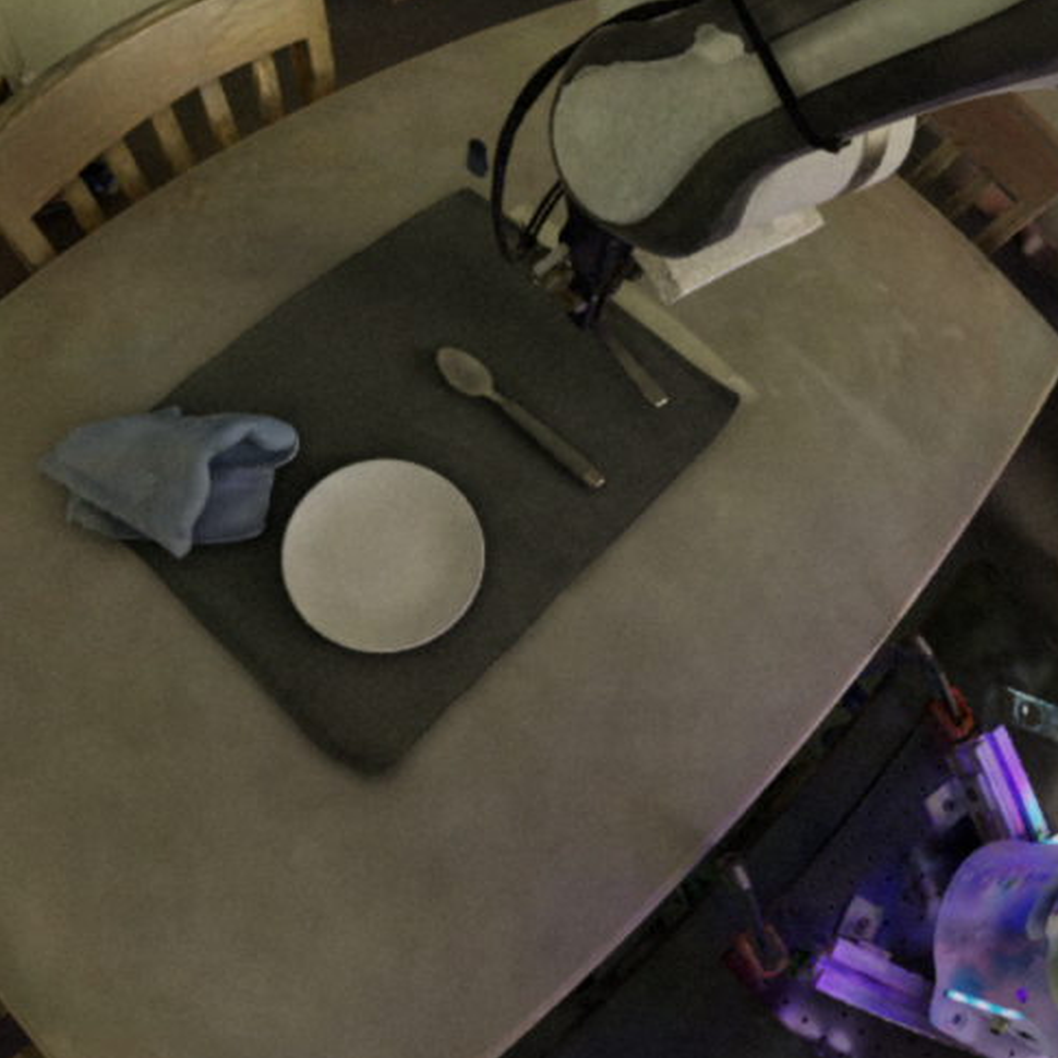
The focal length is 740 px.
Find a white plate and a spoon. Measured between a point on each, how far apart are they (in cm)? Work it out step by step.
White plate: pixel (389, 529), depth ~ 52.1 cm
Spoon: pixel (472, 382), depth ~ 56.2 cm
Difference across the image ~ 13.1 cm
Depth difference = 56.2 - 52.1 = 4.1 cm
Straight-line distance = sqrt(difference across the image**2 + depth difference**2) = sqrt(13.1**2 + 4.1**2) = 13.7 cm
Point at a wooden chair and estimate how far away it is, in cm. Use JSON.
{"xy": [984, 125], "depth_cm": 67.0}
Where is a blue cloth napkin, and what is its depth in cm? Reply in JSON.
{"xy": [169, 454], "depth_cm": 47.2}
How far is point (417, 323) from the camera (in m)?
0.57
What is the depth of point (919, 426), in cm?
61.6
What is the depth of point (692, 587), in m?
0.54
